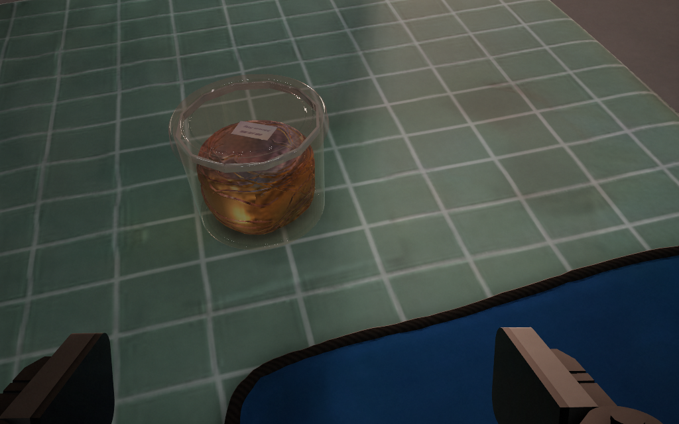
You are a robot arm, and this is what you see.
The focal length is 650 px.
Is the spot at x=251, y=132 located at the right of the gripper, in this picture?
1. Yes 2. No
2.
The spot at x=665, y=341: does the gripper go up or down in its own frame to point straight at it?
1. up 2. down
2.
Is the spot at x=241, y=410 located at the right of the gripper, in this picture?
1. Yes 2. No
2.
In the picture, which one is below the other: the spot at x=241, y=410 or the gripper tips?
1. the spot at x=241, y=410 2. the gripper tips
1.
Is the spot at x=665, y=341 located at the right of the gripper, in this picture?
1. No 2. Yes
2.
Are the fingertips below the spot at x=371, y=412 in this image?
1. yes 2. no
2.
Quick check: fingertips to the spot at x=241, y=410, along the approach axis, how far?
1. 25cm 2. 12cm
2.
